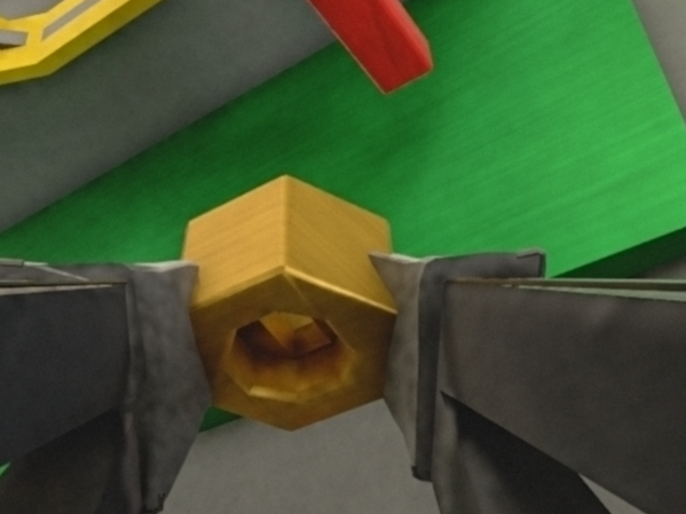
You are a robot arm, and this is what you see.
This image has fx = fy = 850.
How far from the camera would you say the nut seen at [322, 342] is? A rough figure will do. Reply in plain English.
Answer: It's 0.09 m away.
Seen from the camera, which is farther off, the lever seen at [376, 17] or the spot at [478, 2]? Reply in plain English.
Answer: Farther: the spot at [478, 2]
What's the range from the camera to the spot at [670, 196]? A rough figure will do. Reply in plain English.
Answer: About 0.14 m from the camera.
